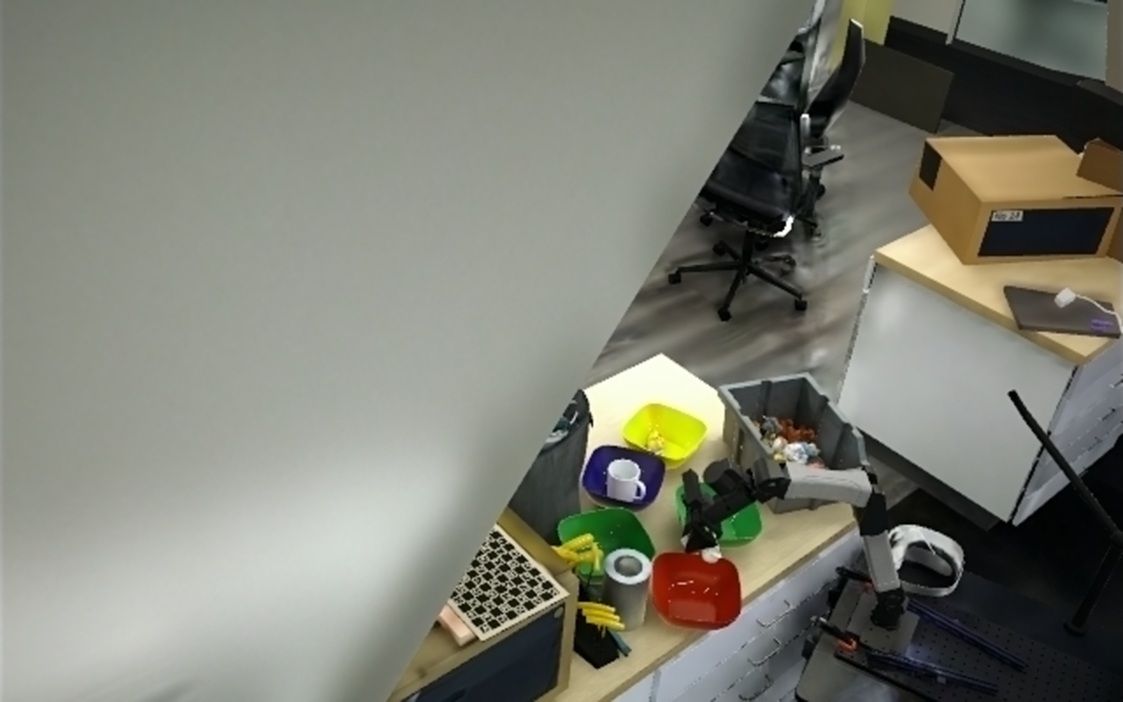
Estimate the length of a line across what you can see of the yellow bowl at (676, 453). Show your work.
Actual size ≈ 18.9 cm
Edges: (632, 416), (694, 450)
Apparent size = √((694 - 632)² + (450 - 416)²) = 71 px
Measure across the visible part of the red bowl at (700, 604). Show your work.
Actual size ≈ 19.4 cm
Edges: (652, 591), (740, 591)
Apparent size = 740 - 652 = 88 px
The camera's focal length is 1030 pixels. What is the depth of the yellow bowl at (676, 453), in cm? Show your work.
Distance = focal length · actual size / apparent size = 1030 · 18.9 / 71 = 274.2 cm
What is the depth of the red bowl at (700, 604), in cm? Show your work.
Distance = focal length · actual size / apparent size = 1030 · 19.4 / 88 = 227.1 cm
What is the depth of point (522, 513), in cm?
232.9
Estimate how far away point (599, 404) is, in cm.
291.7
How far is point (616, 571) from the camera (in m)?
2.252
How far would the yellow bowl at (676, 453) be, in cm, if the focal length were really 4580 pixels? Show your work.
Distance = focal length · actual size / apparent size = 4580 · 18.9 / 71 = 1219.2 cm
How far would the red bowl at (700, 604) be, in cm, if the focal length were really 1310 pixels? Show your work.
Distance = focal length · actual size / apparent size = 1310 · 19.4 / 88 = 288.8 cm
